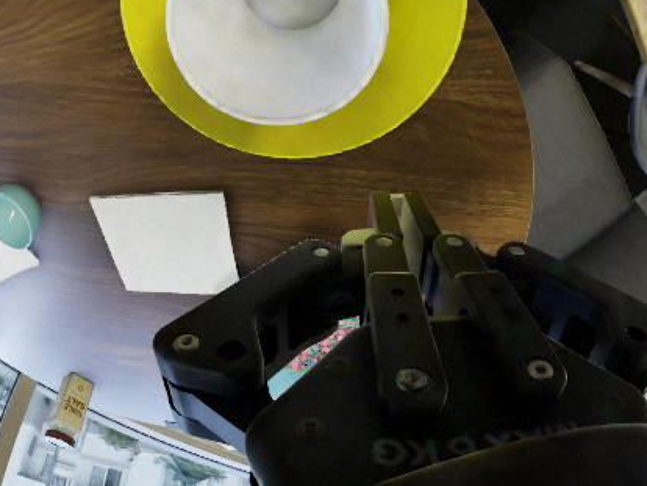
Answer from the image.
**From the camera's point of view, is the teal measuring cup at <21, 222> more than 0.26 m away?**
yes

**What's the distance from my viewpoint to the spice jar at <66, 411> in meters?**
around 0.514 m

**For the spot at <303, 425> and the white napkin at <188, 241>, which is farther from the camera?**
the white napkin at <188, 241>

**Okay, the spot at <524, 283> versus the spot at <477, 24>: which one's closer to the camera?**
the spot at <524, 283>

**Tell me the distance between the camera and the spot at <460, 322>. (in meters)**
around 0.098 m

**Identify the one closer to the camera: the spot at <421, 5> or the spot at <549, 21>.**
the spot at <421, 5>

